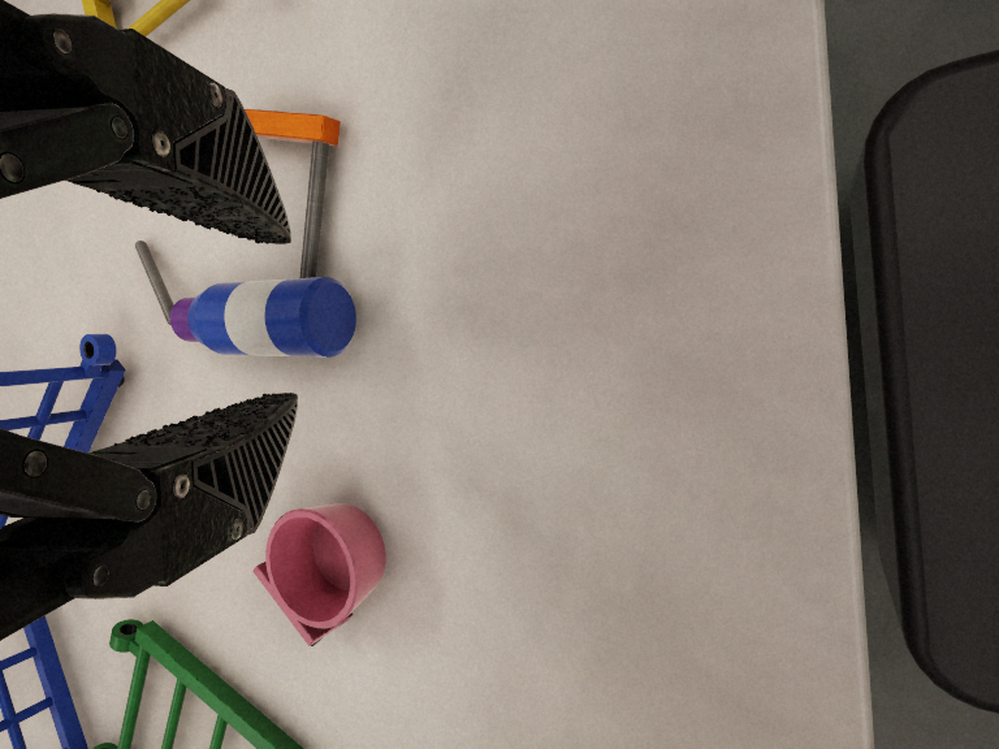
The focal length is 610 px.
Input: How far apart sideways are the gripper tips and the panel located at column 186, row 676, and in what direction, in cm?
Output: Left 7.6 cm
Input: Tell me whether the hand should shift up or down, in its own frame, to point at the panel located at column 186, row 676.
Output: Down
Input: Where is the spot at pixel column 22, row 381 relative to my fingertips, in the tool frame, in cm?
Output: Left 12.8 cm / down 2.5 cm / forward 3.1 cm
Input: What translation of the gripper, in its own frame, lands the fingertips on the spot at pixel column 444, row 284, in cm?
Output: Right 5.1 cm / up 1.2 cm / forward 1.5 cm
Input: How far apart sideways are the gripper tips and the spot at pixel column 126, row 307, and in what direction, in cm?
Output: Left 11.4 cm
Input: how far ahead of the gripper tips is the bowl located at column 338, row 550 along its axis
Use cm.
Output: 2.6 cm
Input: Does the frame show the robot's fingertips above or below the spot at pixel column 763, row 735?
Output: Above
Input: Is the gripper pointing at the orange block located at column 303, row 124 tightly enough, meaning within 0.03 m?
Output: No
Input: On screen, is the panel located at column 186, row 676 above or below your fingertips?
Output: Below
